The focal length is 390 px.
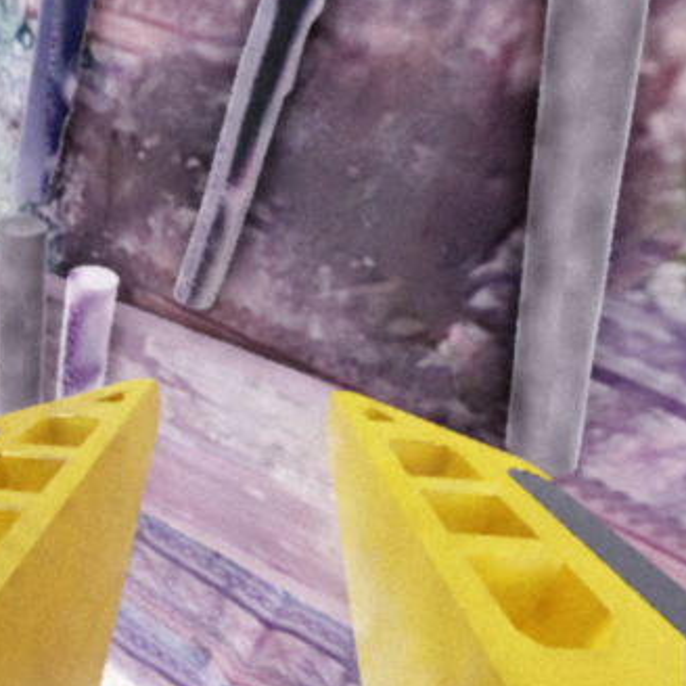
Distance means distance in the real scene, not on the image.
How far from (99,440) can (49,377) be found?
187mm

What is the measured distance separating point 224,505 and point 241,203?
0.163 meters

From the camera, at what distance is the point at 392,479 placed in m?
0.069

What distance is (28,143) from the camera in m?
0.134

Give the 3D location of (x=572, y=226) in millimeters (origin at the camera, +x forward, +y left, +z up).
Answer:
(153, -68, 43)

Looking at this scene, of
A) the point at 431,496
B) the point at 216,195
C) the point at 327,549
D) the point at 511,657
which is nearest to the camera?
the point at 511,657

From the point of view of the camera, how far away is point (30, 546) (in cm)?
4.2

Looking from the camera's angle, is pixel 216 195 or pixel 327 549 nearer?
pixel 216 195

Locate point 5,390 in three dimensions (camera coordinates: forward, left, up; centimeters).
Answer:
(17.3, 17.7, -2.6)

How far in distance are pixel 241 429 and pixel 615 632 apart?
0.168m

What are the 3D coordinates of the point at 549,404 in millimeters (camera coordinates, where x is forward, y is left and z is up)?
(189, -66, -15)

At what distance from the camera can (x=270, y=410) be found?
19.5 cm

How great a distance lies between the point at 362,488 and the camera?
80 mm

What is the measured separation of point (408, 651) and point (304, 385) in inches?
5.53

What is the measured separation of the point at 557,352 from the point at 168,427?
17.3 cm

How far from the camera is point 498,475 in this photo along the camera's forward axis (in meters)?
0.076

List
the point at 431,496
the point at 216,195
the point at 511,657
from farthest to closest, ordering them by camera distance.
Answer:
1. the point at 216,195
2. the point at 431,496
3. the point at 511,657

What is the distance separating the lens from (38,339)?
16.9 cm

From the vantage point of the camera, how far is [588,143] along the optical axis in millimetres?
139

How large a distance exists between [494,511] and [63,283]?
21.5cm

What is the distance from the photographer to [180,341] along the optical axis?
189 mm

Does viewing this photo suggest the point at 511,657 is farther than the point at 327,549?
No
